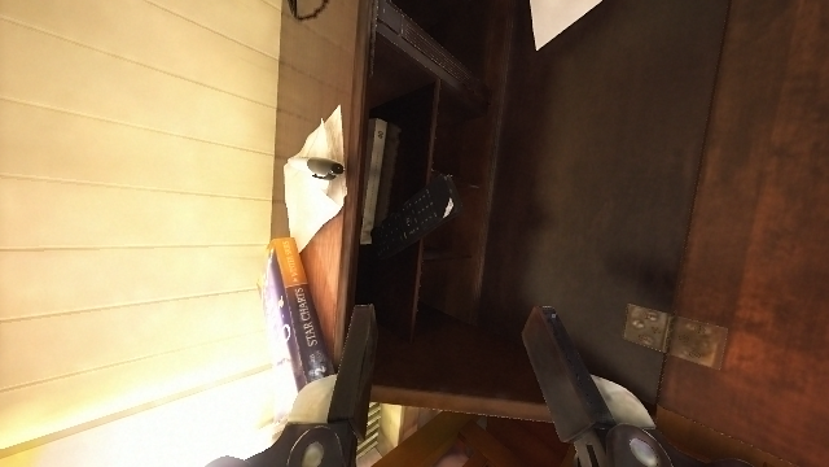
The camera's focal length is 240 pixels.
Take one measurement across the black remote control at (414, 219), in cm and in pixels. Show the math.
Real size ≈ 5.3 cm
Edges: (404, 202), (425, 236)
Size in pixels = √((425 - 404)² + (236 - 202)²) = 40 px
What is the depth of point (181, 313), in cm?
38.4
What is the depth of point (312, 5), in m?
0.30
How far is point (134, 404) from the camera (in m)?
0.36
